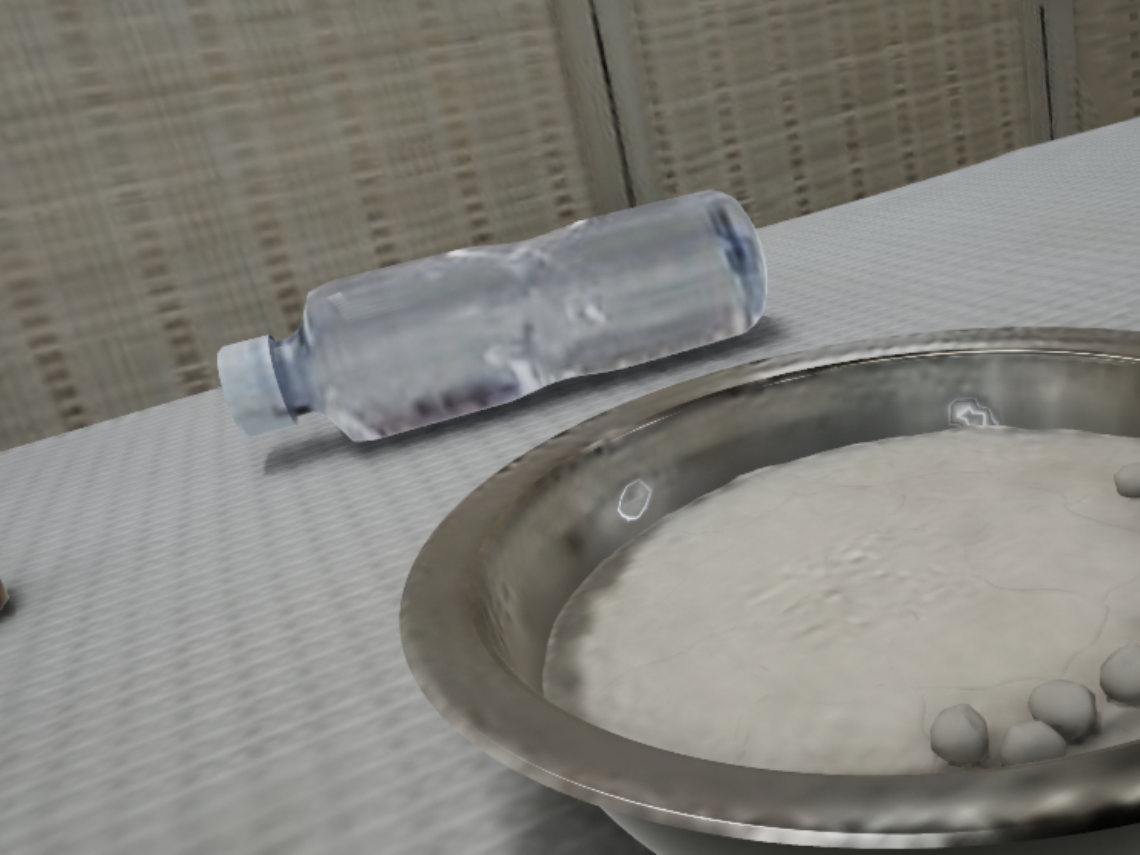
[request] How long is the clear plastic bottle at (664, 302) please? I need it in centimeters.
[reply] roughly 16.5 centimeters
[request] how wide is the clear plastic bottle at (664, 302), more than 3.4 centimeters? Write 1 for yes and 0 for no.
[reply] 1
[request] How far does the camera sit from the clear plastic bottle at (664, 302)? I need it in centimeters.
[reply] roughly 33.8 centimeters
